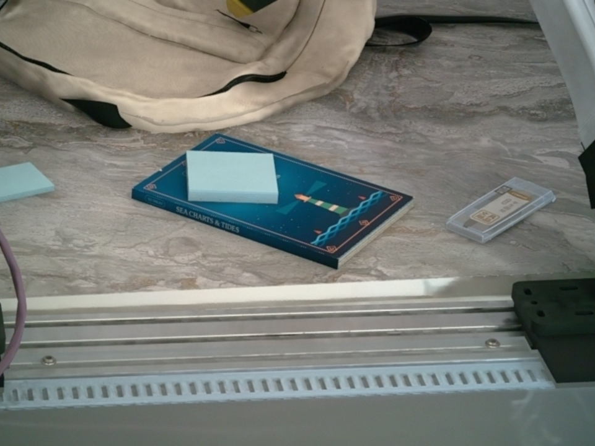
**From the camera, how far is the blue book at (316,214)?**
1.85m

**Give me the range from the camera to the light blue square block at (214,181).**
1.86m

**How far away from the viewer does the spot at (281,325) sit?**
1.70m

**Measure how far the light blue square block at (214,181) and the blue book at (316,214) are from each other.**
0.09m

**please estimate depth for the spot at (255,23)**
2.16m

**Estimate the distance from the camera to the spot at (267,299).**
1.76m

